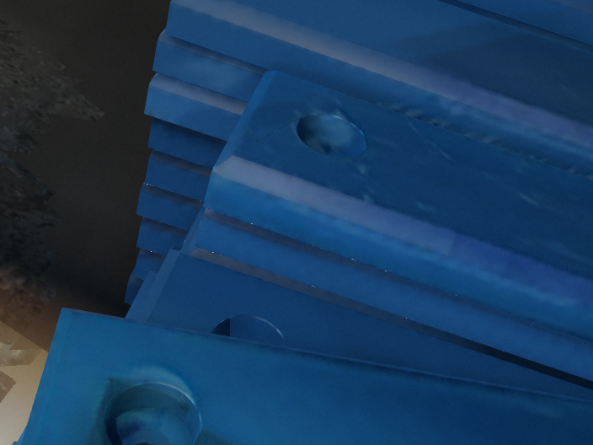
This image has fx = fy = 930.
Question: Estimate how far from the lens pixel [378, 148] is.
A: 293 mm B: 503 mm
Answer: B

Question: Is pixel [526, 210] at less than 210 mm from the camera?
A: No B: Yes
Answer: A

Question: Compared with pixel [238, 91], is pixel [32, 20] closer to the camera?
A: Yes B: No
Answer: B

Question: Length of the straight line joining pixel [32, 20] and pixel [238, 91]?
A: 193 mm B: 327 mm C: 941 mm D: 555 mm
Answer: D

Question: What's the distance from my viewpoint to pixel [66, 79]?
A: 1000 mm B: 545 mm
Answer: A

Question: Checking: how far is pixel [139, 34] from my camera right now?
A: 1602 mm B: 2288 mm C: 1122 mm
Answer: C

